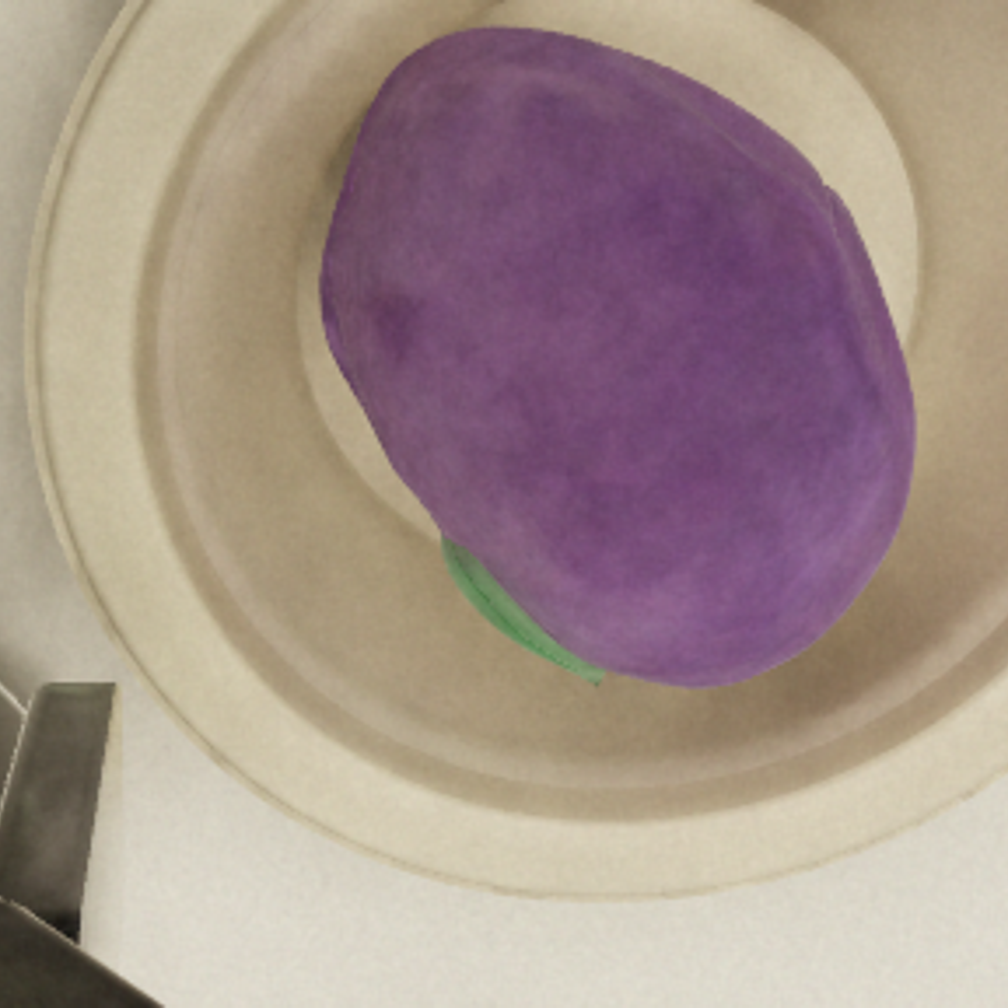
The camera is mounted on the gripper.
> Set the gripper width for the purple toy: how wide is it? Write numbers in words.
Sixty-three millimetres
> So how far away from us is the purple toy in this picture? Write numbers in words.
Two hundred twelve millimetres
